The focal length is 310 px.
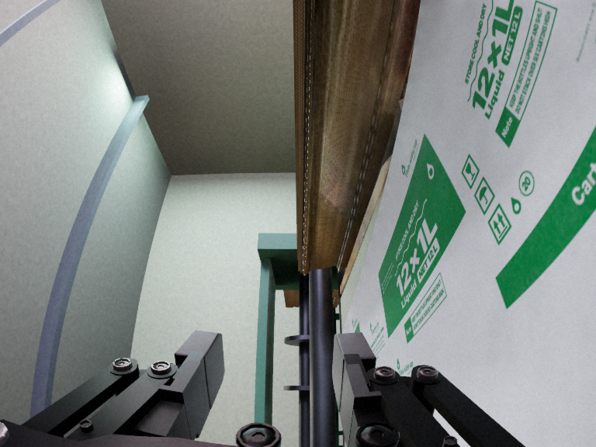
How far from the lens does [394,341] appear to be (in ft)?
1.860

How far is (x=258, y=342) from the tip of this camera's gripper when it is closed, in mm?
1465

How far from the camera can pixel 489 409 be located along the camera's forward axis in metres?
0.228

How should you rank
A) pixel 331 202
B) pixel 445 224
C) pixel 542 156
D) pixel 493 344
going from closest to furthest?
pixel 542 156
pixel 493 344
pixel 445 224
pixel 331 202

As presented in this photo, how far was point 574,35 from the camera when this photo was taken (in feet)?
0.397

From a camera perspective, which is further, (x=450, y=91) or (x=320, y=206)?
(x=320, y=206)

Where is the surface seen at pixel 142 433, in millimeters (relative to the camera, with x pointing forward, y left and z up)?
(42, 29, -39)

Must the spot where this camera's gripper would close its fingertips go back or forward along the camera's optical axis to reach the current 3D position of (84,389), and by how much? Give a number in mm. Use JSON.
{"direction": "back", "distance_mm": 42}

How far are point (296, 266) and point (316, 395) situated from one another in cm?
76.8

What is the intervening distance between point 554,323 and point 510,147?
15.8cm

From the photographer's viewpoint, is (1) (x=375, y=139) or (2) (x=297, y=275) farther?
(2) (x=297, y=275)

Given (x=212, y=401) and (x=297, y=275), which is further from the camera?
(x=297, y=275)

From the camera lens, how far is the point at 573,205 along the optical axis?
0.153m

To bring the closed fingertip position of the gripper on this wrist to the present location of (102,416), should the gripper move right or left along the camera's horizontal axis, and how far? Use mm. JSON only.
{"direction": "left", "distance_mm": 29}

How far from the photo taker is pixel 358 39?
18.46 inches

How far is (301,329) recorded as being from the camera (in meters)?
1.691

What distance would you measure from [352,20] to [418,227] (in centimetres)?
36.8

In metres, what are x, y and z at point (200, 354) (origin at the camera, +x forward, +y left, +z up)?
(0.071, 0.025, -0.033)

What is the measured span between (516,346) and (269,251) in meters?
1.446

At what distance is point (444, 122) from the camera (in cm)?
36.0

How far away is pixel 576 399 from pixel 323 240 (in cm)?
96.5

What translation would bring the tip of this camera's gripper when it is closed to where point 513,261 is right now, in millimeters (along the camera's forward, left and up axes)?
(139, -201, 7)

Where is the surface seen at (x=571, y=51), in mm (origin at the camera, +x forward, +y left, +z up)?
(129, -194, 122)

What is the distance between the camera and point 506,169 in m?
0.236

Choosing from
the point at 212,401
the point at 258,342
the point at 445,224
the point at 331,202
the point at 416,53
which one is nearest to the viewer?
the point at 212,401

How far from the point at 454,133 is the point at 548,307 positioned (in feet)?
0.786

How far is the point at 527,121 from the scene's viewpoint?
0.198 m
